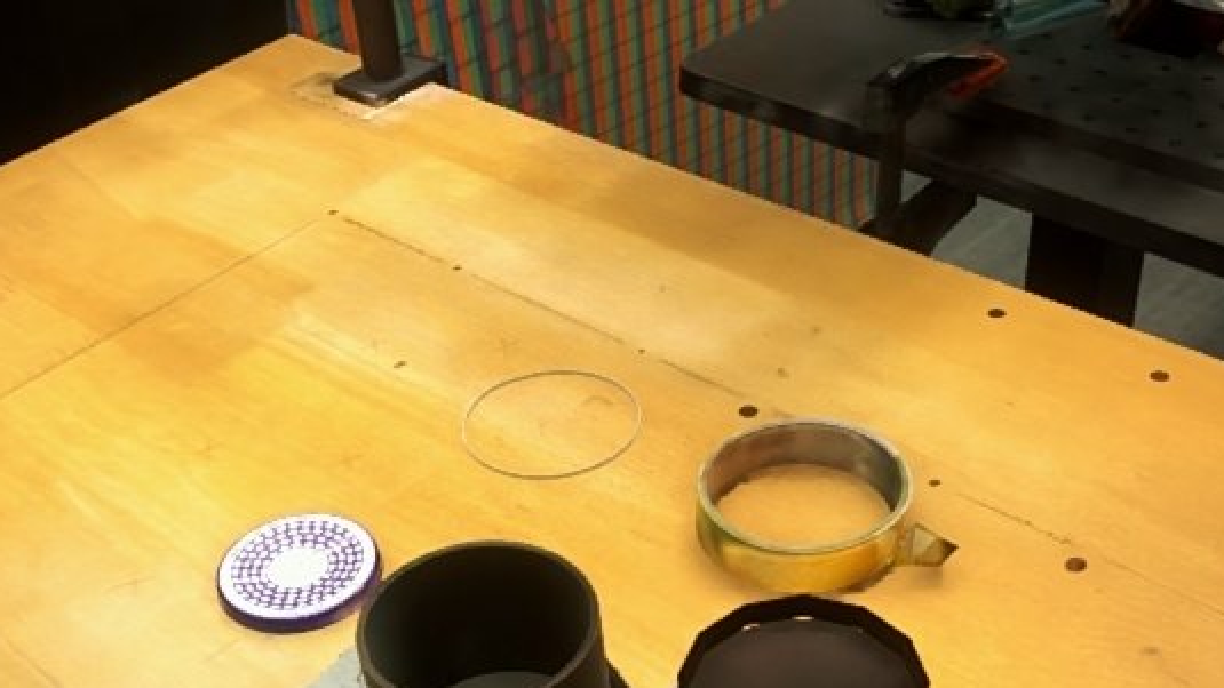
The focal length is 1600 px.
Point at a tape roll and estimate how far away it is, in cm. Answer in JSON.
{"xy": [799, 561], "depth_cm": 58.9}
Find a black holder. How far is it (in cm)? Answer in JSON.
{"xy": [442, 684], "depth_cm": 57.7}
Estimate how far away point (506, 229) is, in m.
0.84
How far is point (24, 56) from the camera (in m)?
0.98
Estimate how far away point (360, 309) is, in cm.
79.5
